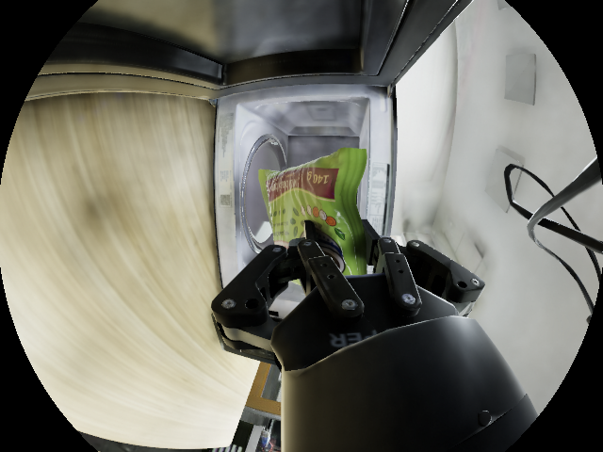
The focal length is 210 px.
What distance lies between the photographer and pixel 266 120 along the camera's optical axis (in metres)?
0.33

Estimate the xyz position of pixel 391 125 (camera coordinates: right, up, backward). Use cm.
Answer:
(10.6, 11.8, -21.1)

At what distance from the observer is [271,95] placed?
23.2 cm

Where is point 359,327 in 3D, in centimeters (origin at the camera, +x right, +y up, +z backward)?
(2.2, -3.8, -7.0)

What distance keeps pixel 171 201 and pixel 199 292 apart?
144 mm

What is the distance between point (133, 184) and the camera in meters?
0.16

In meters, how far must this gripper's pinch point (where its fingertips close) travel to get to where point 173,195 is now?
0.20

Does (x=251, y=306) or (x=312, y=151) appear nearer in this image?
(x=251, y=306)

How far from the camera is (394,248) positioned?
0.12m

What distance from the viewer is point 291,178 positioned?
187 millimetres

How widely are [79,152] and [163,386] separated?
11.44 inches

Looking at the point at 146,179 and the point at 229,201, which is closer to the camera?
the point at 146,179

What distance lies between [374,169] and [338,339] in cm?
20.7

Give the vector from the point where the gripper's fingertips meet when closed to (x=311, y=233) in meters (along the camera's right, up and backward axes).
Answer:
(-0.021, -0.001, 0.029)

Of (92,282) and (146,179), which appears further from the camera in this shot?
(146,179)

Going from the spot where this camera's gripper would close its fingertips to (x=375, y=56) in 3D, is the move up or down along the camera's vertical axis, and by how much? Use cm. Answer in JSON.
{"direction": "up", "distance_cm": 13.4}

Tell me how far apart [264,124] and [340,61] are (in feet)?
0.69

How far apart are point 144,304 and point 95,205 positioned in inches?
4.77

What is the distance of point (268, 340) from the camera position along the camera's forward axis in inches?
2.86

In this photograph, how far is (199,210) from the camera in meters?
0.28

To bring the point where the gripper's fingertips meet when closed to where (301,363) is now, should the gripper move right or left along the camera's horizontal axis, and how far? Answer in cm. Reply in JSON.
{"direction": "left", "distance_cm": 2.8}

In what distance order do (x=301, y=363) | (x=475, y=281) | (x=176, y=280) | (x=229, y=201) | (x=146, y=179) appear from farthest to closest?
(x=229, y=201) → (x=176, y=280) → (x=146, y=179) → (x=475, y=281) → (x=301, y=363)

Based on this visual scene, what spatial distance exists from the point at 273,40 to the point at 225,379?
545mm

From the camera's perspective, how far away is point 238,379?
398mm

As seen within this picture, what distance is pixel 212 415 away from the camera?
27.2cm

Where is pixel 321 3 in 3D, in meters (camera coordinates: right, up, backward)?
(0.012, 0.137, -0.075)

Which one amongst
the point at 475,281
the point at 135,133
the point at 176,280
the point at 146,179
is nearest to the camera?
the point at 475,281
